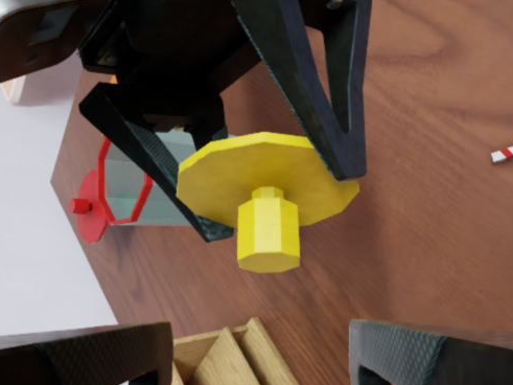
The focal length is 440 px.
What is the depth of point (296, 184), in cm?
16.4
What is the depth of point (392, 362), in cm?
7.4
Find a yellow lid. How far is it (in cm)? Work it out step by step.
Position in the image: (263, 206)
Endpoints: (205, 145), (301, 225)
Size in the image = sqrt((301 - 205)**2 + (225 - 145)**2) = 125 px
True size ~ 4.5 cm
Depth = focal length * true size / size in the image = 440 * 4.5 / 125 = 15.8 cm
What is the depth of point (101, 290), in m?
0.783
